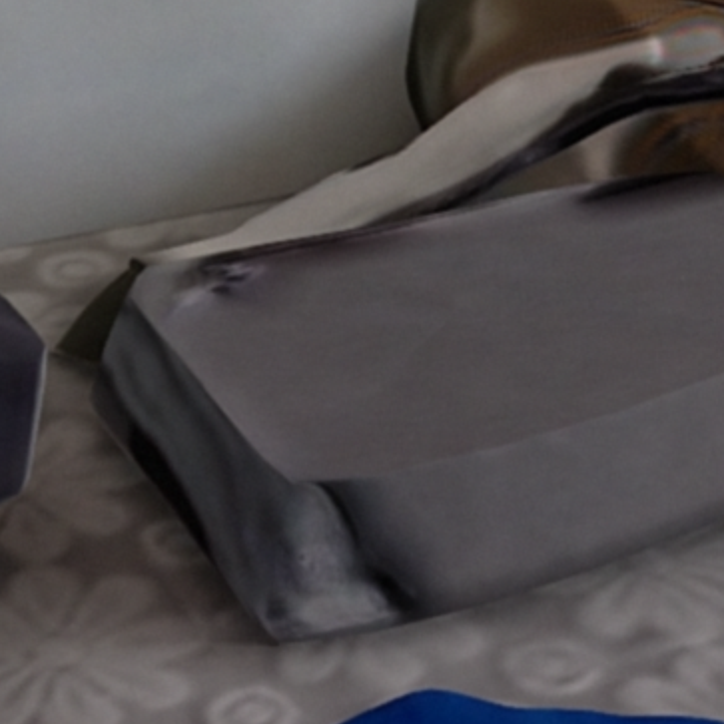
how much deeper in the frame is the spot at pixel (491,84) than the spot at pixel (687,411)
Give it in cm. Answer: 17.2 cm
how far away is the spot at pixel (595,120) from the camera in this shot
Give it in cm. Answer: 119.9 cm
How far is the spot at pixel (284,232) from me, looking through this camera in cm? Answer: 119.5 cm
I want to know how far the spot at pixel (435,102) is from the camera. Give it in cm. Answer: 124.6 cm
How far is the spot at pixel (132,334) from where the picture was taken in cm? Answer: 108.6 cm
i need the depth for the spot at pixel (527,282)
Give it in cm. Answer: 110.8 cm
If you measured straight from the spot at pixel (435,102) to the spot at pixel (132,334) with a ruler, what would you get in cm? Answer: 21.5 cm
